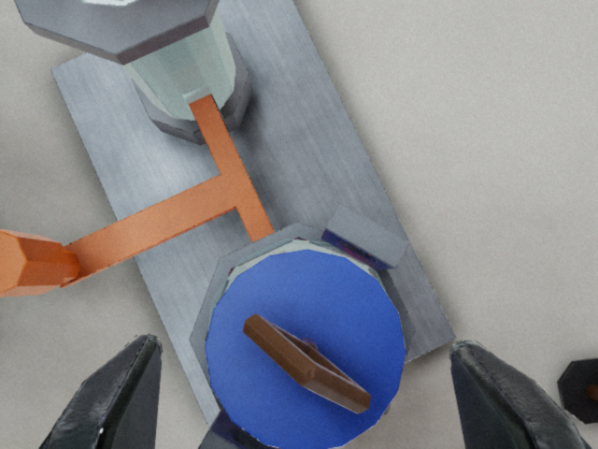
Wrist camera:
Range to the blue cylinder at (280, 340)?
85mm
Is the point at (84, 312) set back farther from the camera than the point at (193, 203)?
Yes
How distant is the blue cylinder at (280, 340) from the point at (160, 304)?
152mm
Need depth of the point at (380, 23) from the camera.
247mm
